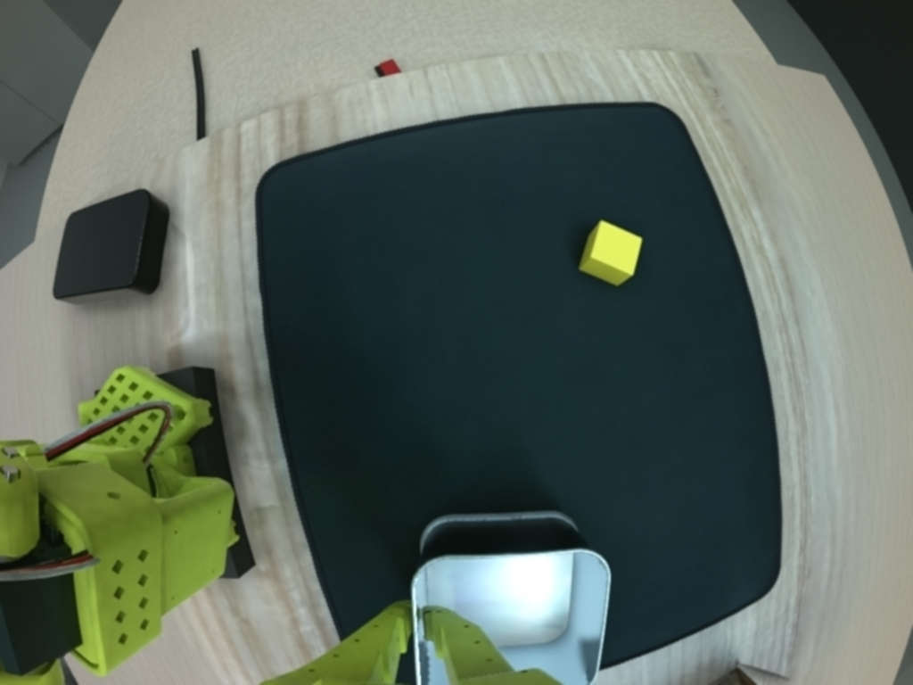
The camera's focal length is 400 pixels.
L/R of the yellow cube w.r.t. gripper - Right.
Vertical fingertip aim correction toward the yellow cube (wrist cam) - Up.
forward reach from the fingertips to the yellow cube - 17 mm.
